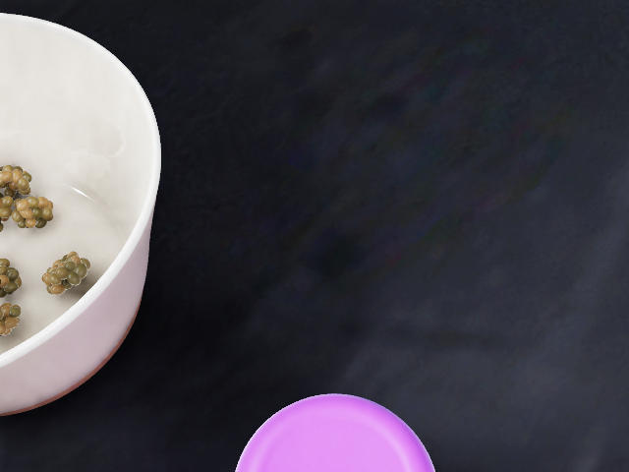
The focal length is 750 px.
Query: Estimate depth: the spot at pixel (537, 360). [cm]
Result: 26.0 cm
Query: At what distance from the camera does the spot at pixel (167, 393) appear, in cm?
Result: 25.5 cm
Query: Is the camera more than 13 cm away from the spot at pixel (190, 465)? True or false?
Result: True
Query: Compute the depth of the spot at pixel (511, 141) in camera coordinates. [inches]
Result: 12.2 in
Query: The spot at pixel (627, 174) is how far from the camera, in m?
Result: 0.301 m
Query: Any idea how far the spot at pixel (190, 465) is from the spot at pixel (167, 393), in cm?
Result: 2.6 cm
